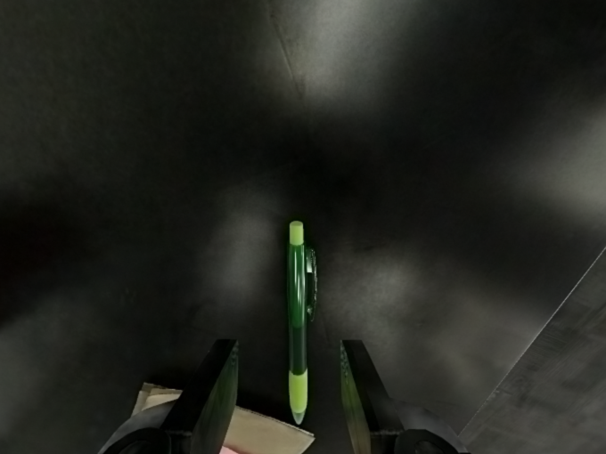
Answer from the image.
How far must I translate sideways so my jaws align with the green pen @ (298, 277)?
0.003 m right.

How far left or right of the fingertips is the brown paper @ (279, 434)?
0.009 m left.

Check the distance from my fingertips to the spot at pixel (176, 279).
0.074 m.

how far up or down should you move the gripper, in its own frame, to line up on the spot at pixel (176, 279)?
0.021 m up.

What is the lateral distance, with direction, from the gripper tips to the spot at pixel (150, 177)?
0.064 m left.

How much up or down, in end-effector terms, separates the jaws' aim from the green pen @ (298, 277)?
0.026 m up.

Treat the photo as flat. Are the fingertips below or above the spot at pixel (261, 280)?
Below.

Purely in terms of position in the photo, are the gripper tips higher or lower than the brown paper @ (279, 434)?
Higher.

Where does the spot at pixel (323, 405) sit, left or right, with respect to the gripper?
Right.

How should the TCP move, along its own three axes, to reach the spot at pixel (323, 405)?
0.020 m right; 0.070 m down; 0.073 m forward.

